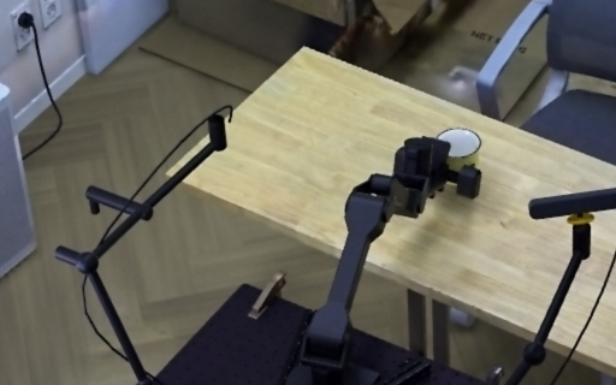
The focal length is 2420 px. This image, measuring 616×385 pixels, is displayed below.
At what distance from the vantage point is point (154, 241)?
237.42 inches

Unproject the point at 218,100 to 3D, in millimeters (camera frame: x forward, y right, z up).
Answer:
(6426, -238, 244)

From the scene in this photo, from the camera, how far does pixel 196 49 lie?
6.576m

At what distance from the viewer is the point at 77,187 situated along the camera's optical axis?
6202 mm

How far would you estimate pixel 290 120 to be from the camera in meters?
5.264

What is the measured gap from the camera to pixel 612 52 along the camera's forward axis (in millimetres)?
5534

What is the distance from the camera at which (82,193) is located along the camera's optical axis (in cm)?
618.4

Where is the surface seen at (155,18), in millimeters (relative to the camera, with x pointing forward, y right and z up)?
(6689, -420, 480)

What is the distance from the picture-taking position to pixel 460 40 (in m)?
6.533

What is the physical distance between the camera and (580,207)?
421.2 centimetres

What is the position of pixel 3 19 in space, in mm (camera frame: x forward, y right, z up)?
(6164, -775, 439)

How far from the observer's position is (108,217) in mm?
6108
